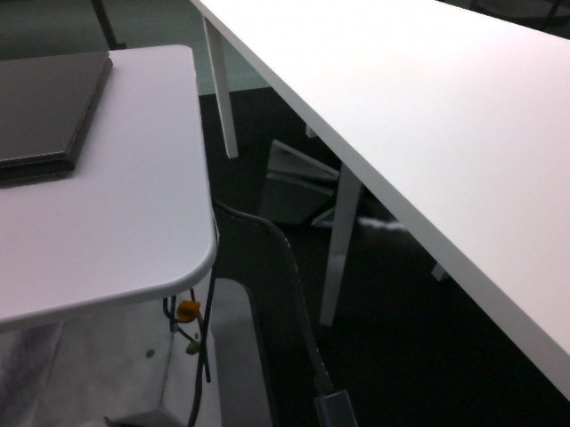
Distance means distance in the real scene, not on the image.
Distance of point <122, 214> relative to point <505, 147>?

approximately 412 millimetres

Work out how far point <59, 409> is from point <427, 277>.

approximately 1102 millimetres

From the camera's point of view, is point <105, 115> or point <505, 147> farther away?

point <505, 147>

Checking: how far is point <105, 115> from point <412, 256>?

approximately 1115 millimetres

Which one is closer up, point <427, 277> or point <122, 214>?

point <122, 214>

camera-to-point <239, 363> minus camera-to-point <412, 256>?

approximately -434 millimetres

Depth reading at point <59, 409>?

approximately 246 millimetres

